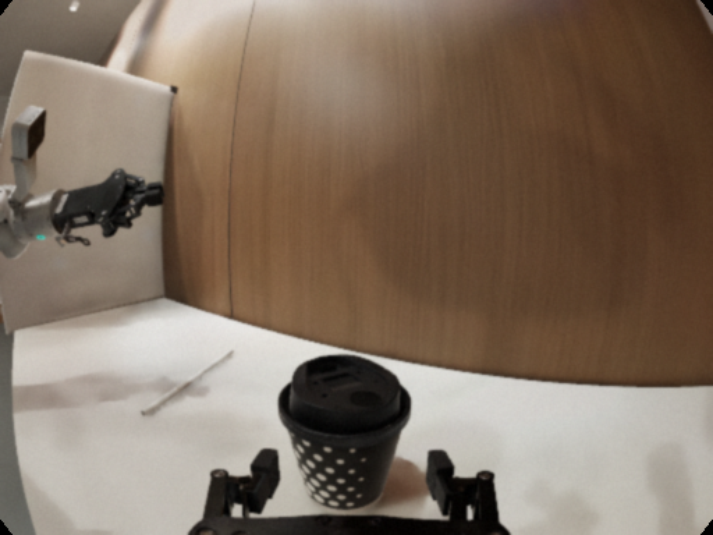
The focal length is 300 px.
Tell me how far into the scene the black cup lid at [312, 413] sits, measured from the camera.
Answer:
15.6 cm
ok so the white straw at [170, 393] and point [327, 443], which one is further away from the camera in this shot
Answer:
the white straw at [170, 393]
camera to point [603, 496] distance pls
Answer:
13.4 cm
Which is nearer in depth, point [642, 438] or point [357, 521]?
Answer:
point [357, 521]
